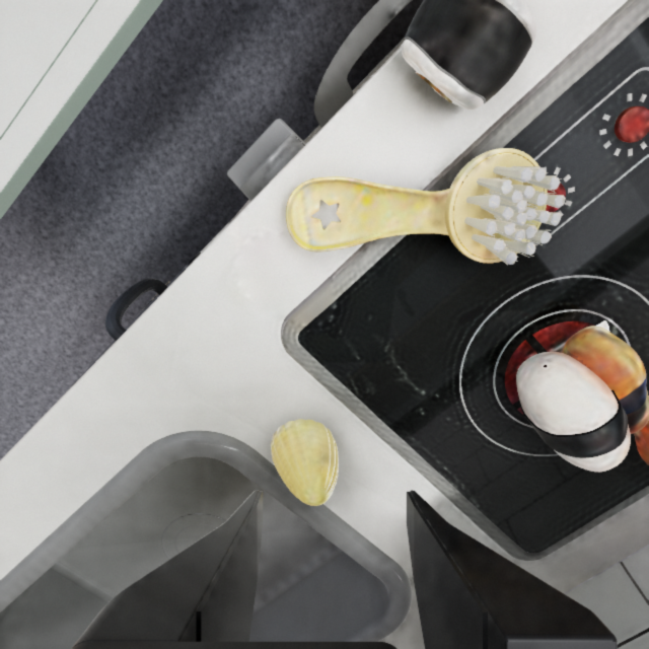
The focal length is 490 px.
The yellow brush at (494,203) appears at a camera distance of 6.1 inches.
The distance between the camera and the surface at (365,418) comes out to 8.8 inches.
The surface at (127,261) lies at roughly 33.6 inches from the camera.
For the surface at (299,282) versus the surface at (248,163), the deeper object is the surface at (248,163).
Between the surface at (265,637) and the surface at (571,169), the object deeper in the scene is the surface at (265,637).
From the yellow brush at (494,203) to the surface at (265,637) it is 12.8 inches.
